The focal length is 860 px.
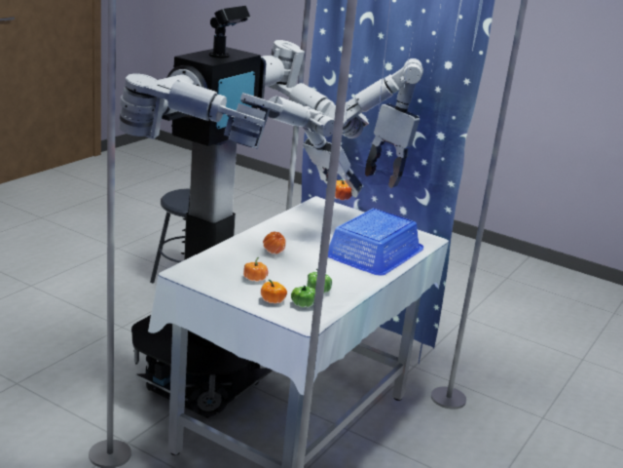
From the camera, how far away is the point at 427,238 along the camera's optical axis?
333.7 centimetres

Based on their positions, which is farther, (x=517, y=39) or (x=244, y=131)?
(x=517, y=39)

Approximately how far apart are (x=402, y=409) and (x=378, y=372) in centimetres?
27.3

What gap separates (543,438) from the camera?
3468mm

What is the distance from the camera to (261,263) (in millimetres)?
2871

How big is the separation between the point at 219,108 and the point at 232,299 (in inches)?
23.60

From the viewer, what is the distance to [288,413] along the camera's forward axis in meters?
2.77

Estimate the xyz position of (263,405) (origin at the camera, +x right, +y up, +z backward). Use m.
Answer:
(-0.195, -0.693, -3.490)

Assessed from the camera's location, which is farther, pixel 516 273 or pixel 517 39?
pixel 516 273

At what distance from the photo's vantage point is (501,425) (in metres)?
3.52

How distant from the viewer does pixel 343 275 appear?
296.6 centimetres

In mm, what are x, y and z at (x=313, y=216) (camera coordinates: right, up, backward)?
(10, 68, -3424)

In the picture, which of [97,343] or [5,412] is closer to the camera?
[5,412]

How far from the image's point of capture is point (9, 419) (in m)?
3.25

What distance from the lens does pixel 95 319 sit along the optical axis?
398.1cm

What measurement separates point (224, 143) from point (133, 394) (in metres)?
1.12

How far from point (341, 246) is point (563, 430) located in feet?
4.22
